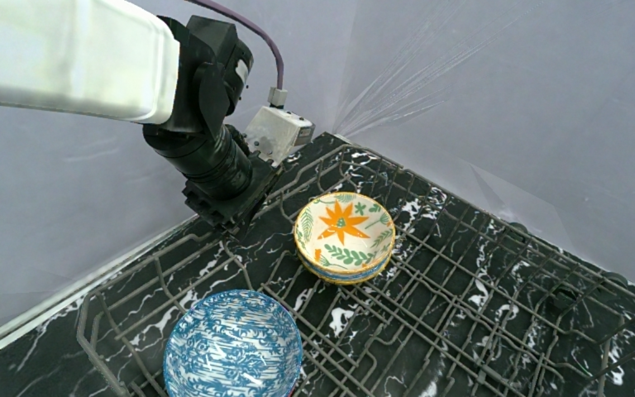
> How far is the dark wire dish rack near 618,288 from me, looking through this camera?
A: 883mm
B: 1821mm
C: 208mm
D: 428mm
D
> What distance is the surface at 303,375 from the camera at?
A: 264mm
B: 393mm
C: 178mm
B
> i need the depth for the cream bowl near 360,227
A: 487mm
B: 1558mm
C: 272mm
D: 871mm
A
